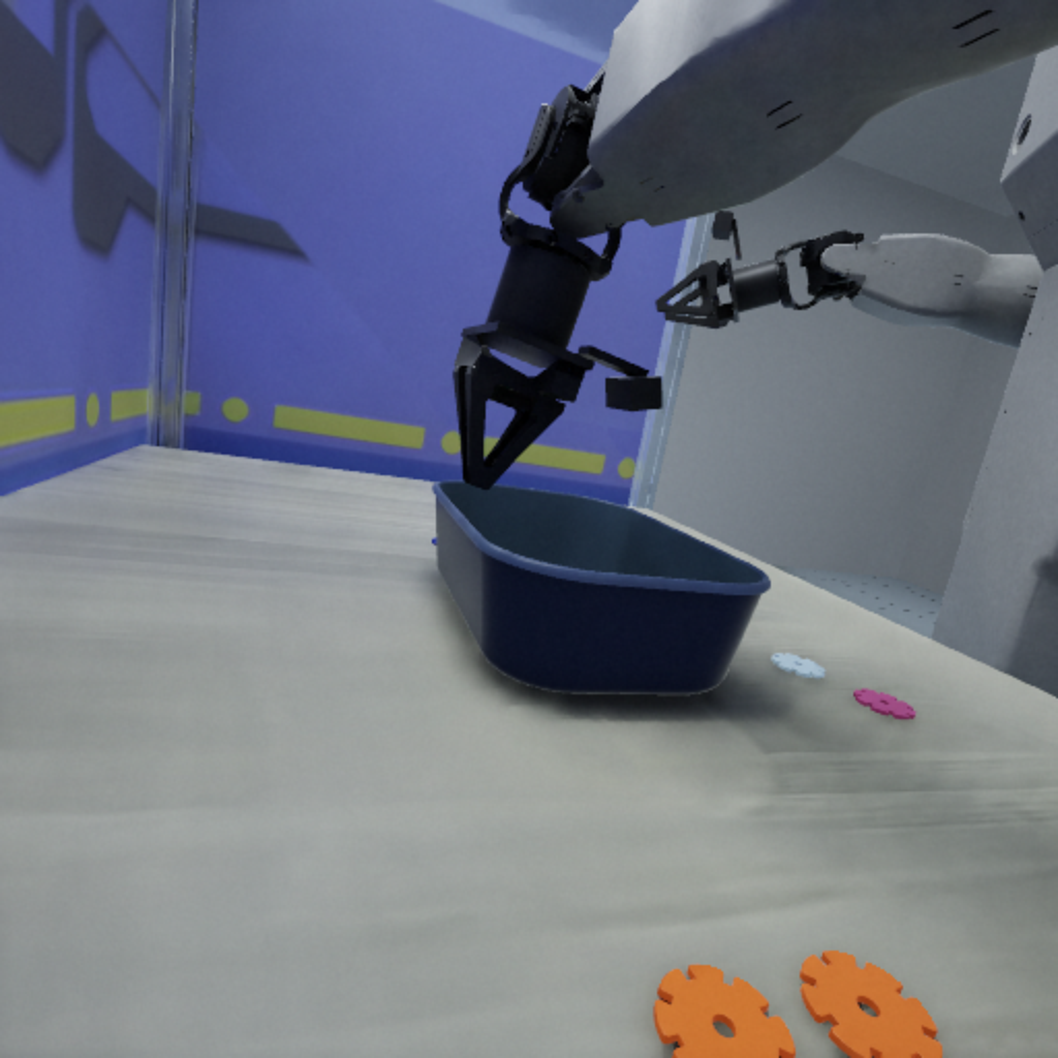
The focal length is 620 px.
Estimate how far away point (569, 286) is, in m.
0.39
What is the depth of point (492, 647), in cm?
31.3
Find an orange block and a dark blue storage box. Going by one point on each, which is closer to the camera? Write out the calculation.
Orange block: pixel (889, 1040), depth ~ 15.2 cm
Dark blue storage box: pixel (540, 600), depth ~ 28.9 cm
Depths: 15.2 < 28.9
Closer: orange block
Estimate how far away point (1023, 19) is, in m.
0.23
